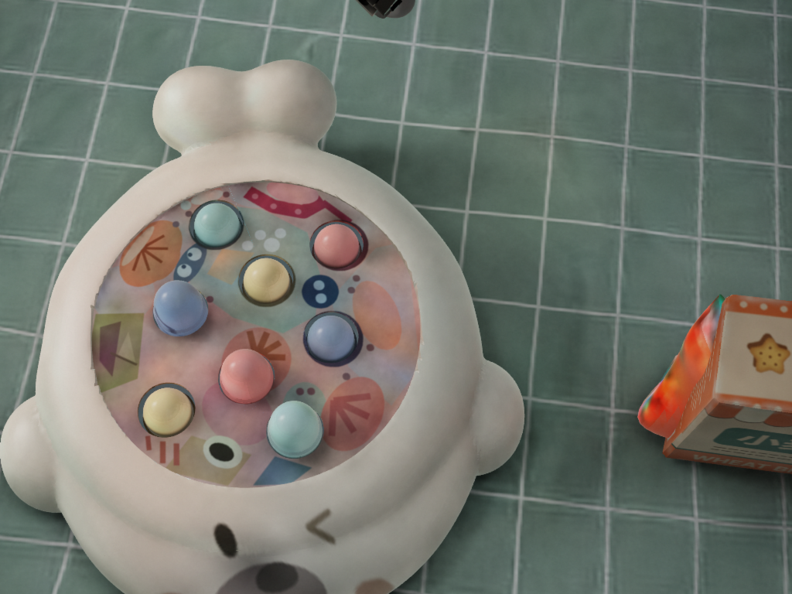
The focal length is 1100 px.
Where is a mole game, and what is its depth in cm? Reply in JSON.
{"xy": [271, 360], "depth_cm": 46.5}
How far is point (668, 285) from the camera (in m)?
0.535
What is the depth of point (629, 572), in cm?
47.6
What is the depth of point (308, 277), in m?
0.480
